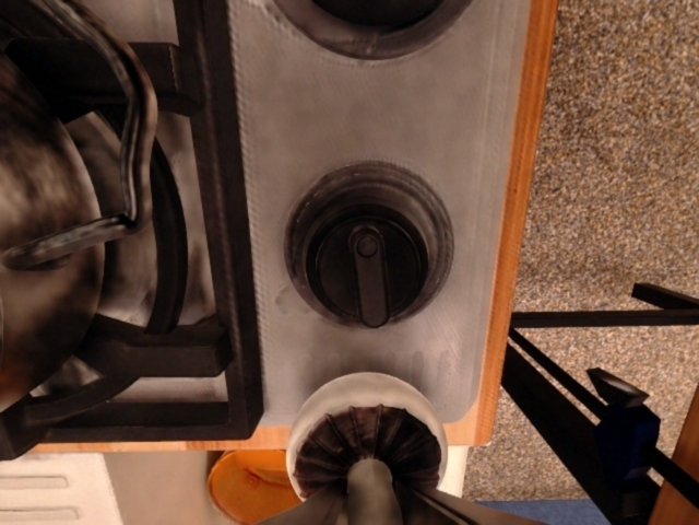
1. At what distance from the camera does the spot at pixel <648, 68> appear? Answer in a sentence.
The estimated depth of the spot at pixel <648, 68> from the camera is 55.6cm.
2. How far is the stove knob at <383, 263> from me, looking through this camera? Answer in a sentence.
In camera coordinates, the stove knob at <383, 263> has a depth of 6.2cm.
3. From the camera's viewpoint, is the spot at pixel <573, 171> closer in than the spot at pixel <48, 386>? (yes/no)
No.
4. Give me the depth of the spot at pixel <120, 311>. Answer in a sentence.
The spot at pixel <120, 311> has a depth from the camera of 8.5cm.
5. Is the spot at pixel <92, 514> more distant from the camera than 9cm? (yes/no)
Yes.
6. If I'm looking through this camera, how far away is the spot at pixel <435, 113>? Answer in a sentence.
The z-distance from the camera to the spot at pixel <435, 113> is 7.5cm.
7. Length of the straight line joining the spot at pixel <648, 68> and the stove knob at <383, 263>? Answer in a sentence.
The direct distance between the spot at pixel <648, 68> and the stove knob at <383, 263> works out to 84.9cm.
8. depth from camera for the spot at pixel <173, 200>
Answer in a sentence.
In camera coordinates, the spot at pixel <173, 200> has a depth of 6.7cm.
